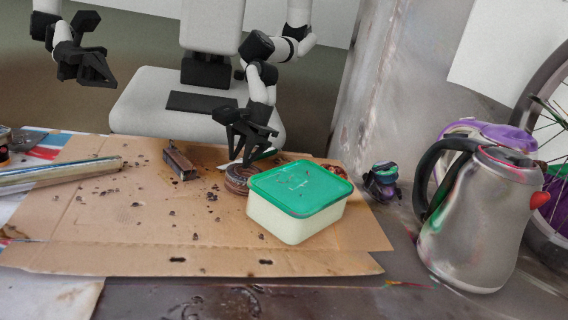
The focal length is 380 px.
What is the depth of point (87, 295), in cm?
51.3
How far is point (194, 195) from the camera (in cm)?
77.0
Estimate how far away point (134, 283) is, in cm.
54.8
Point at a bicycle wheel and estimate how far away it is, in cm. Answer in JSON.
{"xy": [533, 106], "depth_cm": 92.9}
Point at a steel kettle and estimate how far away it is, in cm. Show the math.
Location: (487, 212)
Edge pixels: (436, 275), (502, 144)
Size in pixels = sqrt((502 - 436)^2 + (275 - 144)^2) = 147 px
Actual size: about 25.6 cm
Depth = focal length * actual size / size in pixels = 380 * 25.6 / 147 = 66.2 cm
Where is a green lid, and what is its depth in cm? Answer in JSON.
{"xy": [314, 198], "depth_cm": 71.2}
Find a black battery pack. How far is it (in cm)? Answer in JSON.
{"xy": [178, 162], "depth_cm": 81.8}
